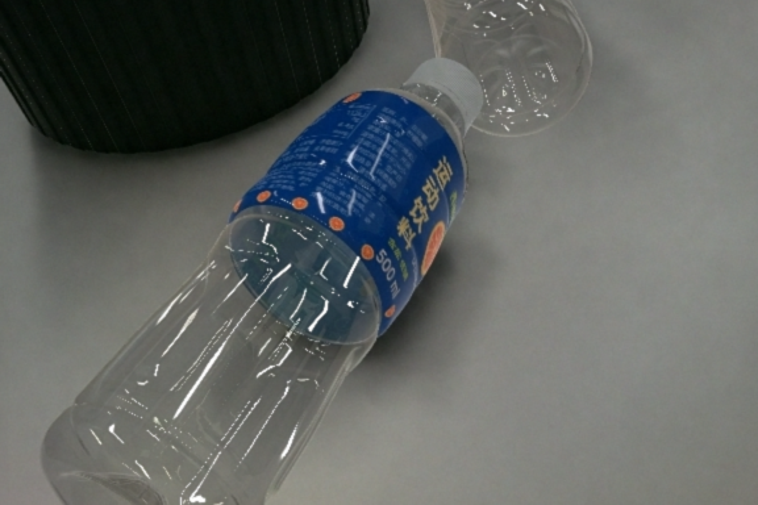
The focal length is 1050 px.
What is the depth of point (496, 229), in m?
0.400
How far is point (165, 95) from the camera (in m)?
0.454
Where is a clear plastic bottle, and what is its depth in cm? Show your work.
Position in the image: (304, 276)
Edge pixels: (207, 256), (347, 374)
Apparent span = sqrt((347 - 207)^2 + (374 - 256)^2) = 183 px
Actual span: about 5.6 cm
Depth = focal length * actual span / apparent span = 1050 * 5.6 / 183 = 32.1 cm
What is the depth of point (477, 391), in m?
0.343
